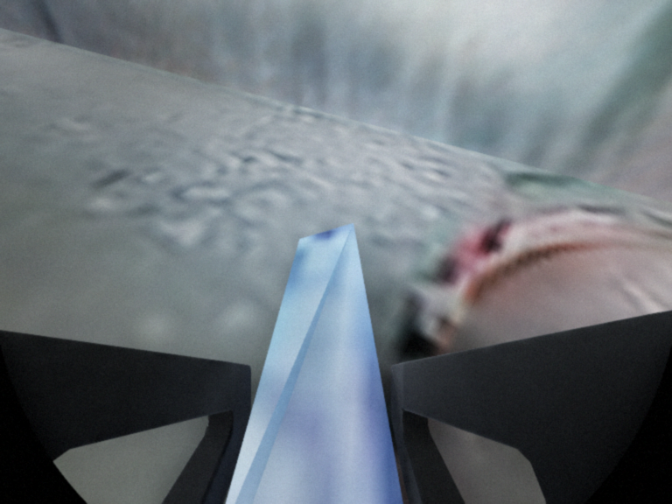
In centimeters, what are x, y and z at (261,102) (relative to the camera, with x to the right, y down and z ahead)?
(-5.9, -11.7, 24.4)

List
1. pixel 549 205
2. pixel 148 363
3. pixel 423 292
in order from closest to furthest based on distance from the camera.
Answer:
pixel 148 363 → pixel 423 292 → pixel 549 205

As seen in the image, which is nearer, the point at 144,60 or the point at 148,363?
the point at 148,363

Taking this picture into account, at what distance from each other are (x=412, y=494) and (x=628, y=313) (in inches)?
5.52

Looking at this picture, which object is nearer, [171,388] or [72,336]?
[171,388]

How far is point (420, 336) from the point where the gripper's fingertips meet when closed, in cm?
5.2

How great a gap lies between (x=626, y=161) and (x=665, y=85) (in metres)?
0.04

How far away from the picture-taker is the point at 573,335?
0.077 ft

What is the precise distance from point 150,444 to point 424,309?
10.5cm

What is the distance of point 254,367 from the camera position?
0.11m

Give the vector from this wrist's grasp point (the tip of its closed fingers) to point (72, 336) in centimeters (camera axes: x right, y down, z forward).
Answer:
(-8.8, -0.9, 2.3)

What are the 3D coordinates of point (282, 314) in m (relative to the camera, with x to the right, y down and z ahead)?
(-0.015, 0.017, 0.087)

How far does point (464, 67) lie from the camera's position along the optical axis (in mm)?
193

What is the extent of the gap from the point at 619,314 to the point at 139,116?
11.66 inches

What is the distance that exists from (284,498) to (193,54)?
29.7 cm

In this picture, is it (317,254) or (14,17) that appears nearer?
(317,254)

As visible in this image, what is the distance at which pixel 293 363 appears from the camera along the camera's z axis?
73mm

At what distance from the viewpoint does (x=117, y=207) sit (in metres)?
0.15

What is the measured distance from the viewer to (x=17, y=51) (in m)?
0.27

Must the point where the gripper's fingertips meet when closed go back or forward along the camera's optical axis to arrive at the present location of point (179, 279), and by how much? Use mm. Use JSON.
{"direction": "forward", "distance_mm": 43}

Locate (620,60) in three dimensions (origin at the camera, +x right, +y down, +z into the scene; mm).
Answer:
(152, -102, 166)

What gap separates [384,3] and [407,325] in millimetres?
186

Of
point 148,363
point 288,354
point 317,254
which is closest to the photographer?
point 148,363

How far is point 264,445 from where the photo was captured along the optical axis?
6.2cm

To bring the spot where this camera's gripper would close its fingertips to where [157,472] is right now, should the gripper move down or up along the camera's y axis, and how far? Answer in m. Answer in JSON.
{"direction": "down", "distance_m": 0.023}

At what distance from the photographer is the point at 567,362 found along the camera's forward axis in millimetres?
24

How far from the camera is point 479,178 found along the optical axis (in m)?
0.20
